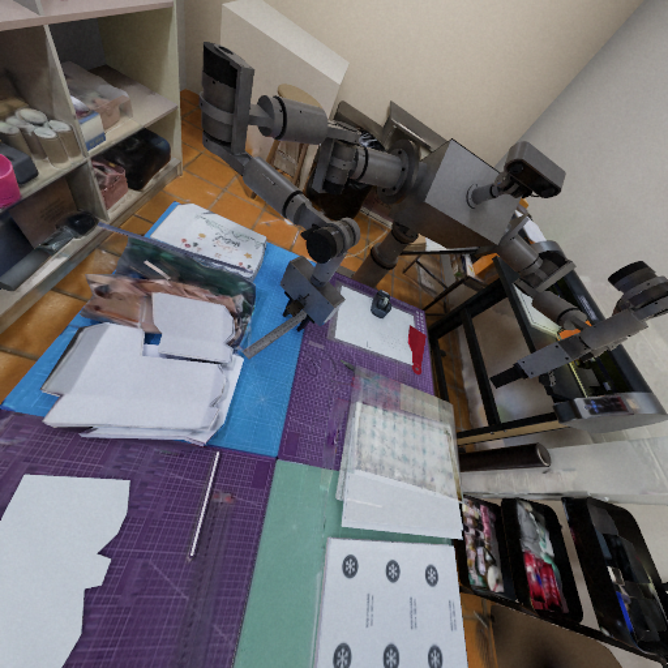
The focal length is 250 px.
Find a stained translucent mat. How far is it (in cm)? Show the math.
Position in the image: (409, 427)
Endpoints: (394, 486), (420, 391)
Size in the image = √((420 − 394)² + (486 − 391)²) = 98 px
True size ≈ 25.8 cm
Depth = focal length × true size / size in the image = 250 × 25.8 / 98 = 65.8 cm
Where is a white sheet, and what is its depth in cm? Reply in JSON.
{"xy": [359, 322], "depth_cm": 81.0}
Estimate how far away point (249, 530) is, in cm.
45.3
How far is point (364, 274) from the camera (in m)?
1.266
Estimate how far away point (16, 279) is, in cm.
100.8
